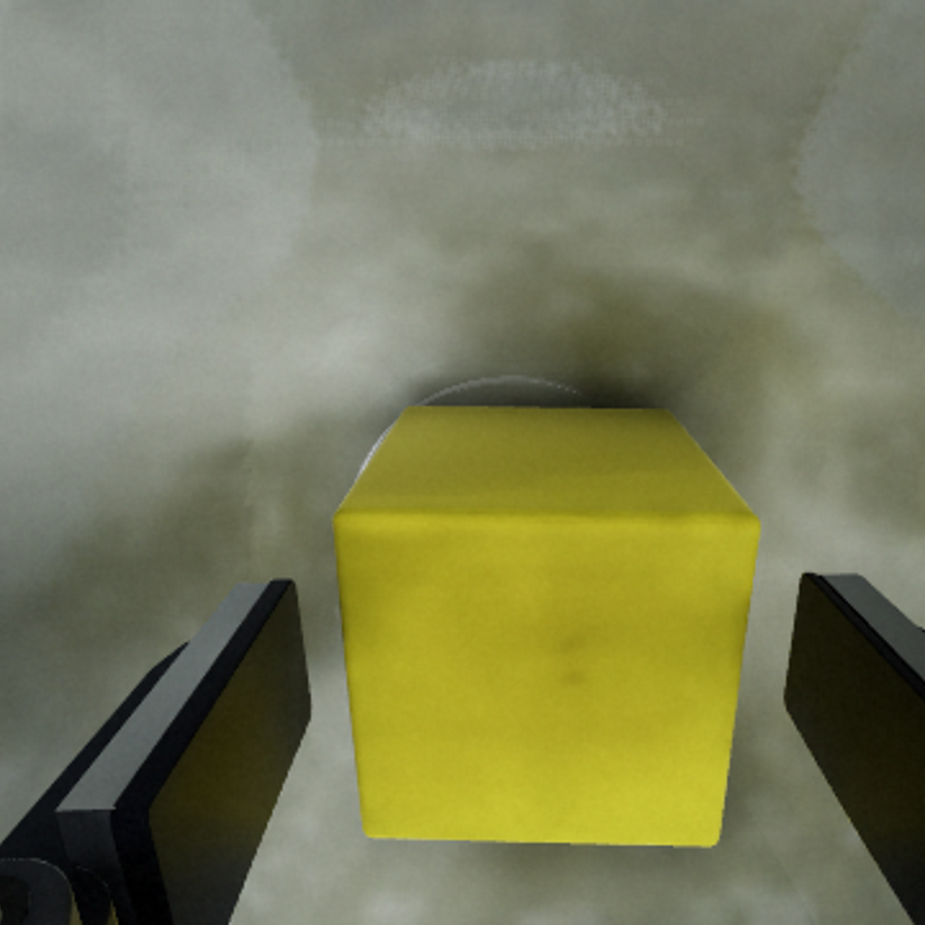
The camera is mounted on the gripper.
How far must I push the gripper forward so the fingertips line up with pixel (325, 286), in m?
About 0.015 m
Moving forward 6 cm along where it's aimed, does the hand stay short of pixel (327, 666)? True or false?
False
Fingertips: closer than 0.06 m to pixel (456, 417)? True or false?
True
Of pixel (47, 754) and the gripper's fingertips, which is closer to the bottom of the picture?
Pixel (47, 754)
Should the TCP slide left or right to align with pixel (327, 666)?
Left
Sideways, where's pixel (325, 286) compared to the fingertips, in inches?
1.3 in left
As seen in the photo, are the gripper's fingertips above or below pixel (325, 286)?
Below
